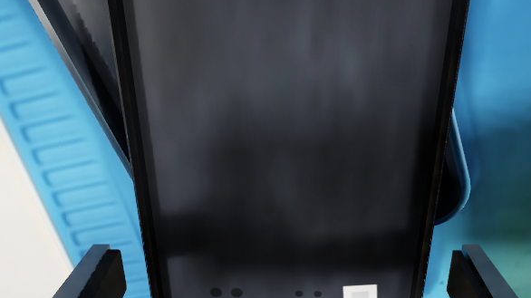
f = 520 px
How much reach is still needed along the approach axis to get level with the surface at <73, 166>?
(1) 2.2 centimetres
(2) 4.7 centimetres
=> (1)
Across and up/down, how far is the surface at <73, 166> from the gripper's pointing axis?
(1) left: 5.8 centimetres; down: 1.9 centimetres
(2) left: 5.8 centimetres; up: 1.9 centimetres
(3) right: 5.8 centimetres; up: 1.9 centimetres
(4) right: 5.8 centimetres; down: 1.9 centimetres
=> (2)
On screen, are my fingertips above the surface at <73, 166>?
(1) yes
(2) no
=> (2)
